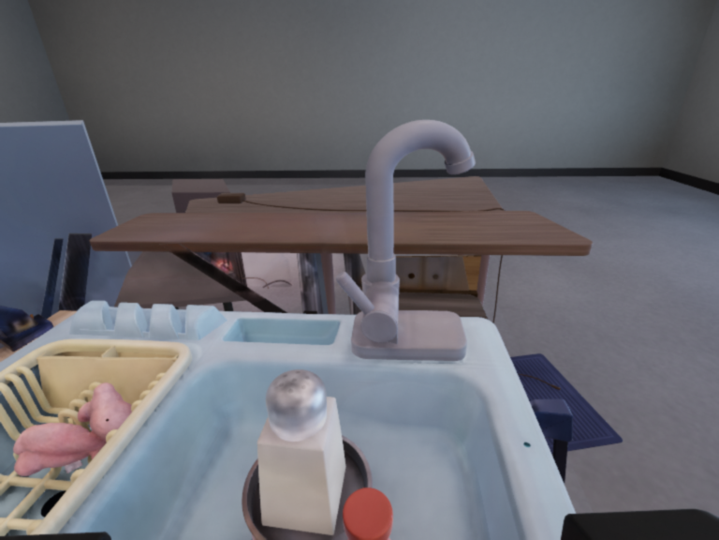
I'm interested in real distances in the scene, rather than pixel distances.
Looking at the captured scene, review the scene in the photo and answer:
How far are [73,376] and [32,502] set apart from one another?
81 mm

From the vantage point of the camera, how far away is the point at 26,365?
26.9 centimetres

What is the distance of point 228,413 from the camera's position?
28.3 centimetres

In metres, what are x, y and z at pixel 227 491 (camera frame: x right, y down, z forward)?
(-0.087, 0.147, 0.238)

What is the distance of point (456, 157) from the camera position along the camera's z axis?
0.846 feet

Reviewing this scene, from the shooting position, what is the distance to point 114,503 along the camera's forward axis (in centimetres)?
18.7

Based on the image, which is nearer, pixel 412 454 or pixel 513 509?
pixel 513 509

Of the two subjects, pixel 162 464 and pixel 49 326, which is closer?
pixel 162 464

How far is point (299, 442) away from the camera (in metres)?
0.151

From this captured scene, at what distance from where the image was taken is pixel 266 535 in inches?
6.68

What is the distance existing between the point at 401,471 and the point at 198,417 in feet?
0.490

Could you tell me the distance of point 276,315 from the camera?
328 millimetres

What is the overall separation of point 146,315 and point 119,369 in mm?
60

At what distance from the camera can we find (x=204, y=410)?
0.875ft

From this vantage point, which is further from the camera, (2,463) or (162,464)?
(2,463)

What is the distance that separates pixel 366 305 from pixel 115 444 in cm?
16.2

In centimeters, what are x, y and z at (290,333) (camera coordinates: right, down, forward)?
(-6.3, 5.8, 32.9)
